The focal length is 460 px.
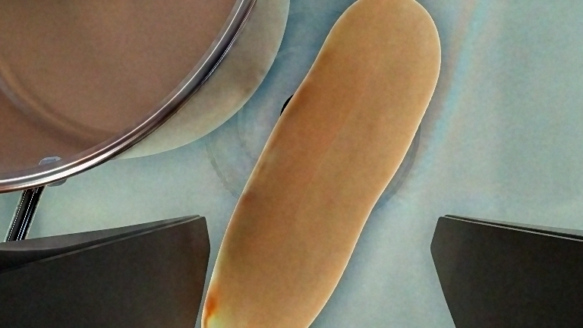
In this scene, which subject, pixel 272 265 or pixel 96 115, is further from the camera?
pixel 96 115

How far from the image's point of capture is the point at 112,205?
0.135 metres

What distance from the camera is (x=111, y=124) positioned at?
130 mm

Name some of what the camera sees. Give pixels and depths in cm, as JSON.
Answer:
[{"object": "orange brown bread roll", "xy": [303, 252], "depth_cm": 10.7}]

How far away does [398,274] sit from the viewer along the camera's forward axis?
132 mm

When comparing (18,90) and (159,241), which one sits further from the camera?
(18,90)

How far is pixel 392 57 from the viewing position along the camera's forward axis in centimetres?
10.5

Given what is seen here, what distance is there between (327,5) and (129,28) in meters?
0.056

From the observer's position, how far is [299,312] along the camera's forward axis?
0.108 meters

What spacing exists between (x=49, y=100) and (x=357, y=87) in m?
0.088

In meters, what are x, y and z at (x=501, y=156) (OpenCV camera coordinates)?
(0.059, -0.002, 0.129)

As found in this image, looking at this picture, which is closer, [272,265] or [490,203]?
[272,265]

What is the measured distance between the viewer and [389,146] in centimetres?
10.8

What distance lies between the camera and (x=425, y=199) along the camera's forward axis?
0.131 meters

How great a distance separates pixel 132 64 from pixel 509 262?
0.106 metres

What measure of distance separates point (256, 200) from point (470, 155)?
0.063m

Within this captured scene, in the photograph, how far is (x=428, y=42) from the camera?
0.356 feet

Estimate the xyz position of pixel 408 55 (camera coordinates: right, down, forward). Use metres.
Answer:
(0.027, -0.025, 0.106)
